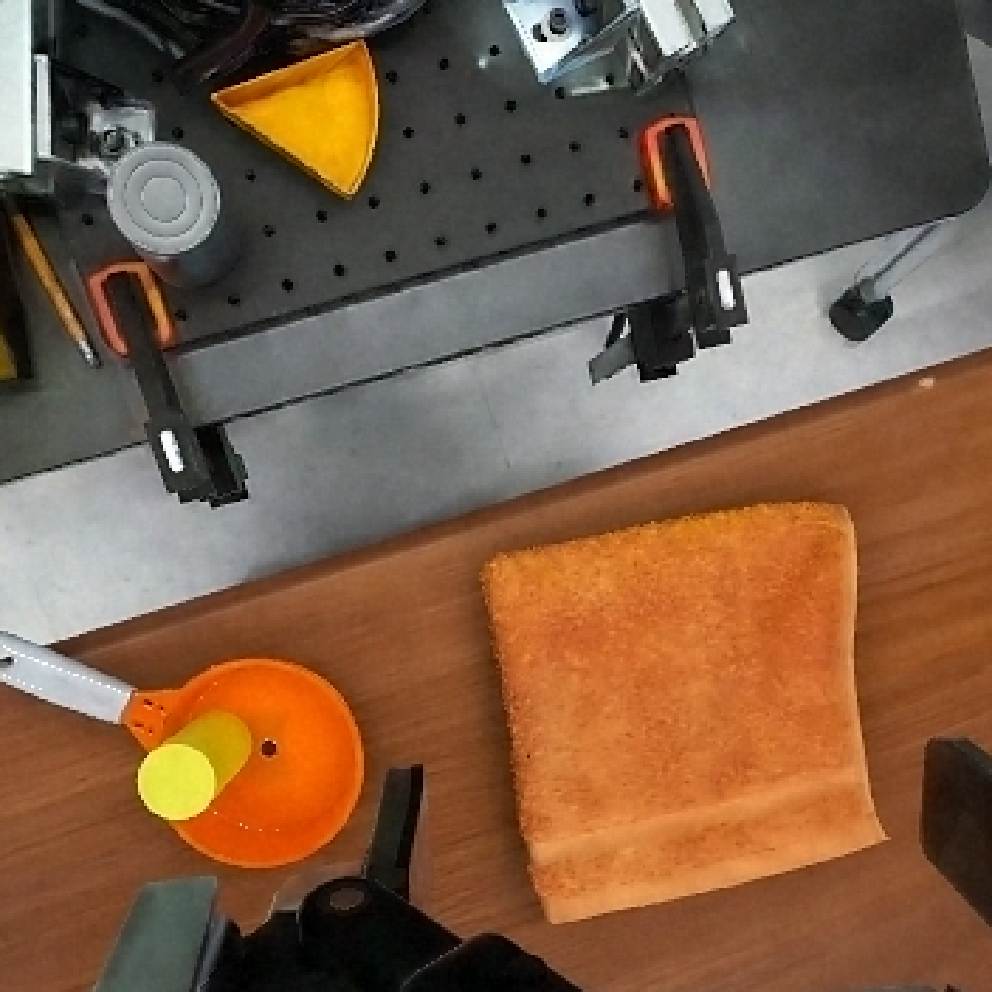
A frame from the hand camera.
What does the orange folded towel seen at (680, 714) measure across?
I'd put it at 16.7 cm.
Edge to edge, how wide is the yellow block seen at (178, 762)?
About 2.7 cm across.
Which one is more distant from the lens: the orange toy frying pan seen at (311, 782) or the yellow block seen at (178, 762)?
The orange toy frying pan, by depth.
